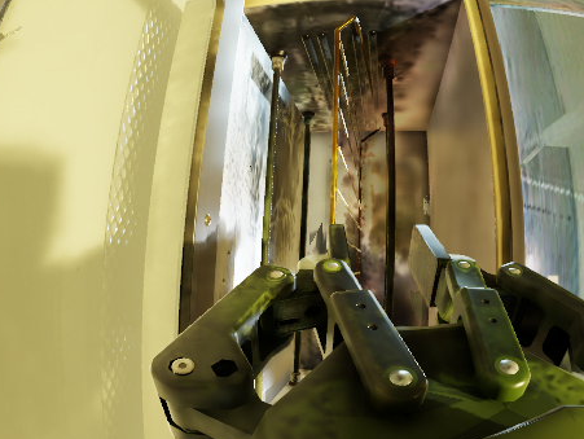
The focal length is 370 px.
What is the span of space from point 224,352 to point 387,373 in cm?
3.7

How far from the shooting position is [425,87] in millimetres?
347

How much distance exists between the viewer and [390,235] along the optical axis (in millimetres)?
287

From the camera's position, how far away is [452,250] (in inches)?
12.03

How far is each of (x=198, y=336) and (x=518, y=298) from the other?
4.18 inches

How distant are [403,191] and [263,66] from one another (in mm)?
263

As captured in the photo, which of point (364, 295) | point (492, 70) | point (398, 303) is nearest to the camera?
point (364, 295)

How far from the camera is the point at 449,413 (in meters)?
0.065

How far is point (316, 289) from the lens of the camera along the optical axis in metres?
0.118

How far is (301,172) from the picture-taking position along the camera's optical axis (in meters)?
0.466

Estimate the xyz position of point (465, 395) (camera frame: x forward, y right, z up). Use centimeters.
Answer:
(7.0, 3.8, -4.0)

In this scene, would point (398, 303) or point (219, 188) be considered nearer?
point (219, 188)

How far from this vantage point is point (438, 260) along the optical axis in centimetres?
12.9

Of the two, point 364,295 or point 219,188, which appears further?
point 219,188

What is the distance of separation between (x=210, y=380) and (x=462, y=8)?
0.872ft

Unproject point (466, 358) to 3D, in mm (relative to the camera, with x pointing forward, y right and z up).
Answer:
(81, 43, -35)

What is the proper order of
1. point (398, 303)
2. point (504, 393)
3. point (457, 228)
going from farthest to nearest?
point (398, 303), point (457, 228), point (504, 393)

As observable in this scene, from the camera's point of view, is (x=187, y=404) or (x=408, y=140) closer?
(x=187, y=404)

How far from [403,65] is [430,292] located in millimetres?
248

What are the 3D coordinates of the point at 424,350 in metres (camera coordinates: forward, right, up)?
(0.085, 0.033, -0.033)

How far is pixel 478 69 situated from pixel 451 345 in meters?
0.183

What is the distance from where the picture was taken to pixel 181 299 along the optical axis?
0.607 ft

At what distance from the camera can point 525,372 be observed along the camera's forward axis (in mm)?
65
